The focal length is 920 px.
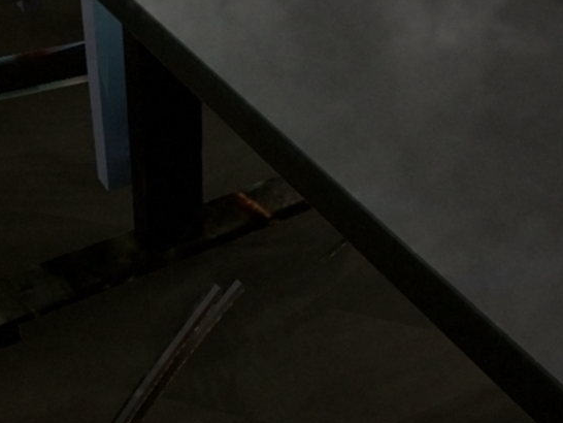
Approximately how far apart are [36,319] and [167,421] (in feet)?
0.781

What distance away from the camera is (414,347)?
120.0 cm

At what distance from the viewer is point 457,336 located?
22.6 cm

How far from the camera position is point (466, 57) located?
303 mm

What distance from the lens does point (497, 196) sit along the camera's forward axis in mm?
249

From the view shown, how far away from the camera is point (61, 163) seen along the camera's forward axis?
4.754ft

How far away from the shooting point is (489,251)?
0.763 ft

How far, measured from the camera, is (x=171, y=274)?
4.171 feet

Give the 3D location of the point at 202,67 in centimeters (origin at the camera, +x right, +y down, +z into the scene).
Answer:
(-2.5, -4.6, 29.4)

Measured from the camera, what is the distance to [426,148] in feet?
0.865

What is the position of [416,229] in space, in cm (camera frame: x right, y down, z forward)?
(3.3, 0.4, 23.7)

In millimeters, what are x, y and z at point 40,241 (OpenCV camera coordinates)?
(-348, 45, 1307)

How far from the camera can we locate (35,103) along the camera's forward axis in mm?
1576
